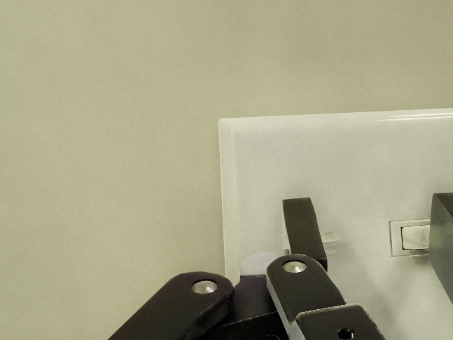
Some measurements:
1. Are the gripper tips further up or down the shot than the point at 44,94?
down
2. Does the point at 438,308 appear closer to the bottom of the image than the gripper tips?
yes
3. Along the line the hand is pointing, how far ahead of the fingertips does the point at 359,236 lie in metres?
roughly 0.014 m
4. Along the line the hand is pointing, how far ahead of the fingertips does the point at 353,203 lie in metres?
roughly 0.019 m
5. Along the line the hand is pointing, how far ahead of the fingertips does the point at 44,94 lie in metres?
roughly 0.039 m
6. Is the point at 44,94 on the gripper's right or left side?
left
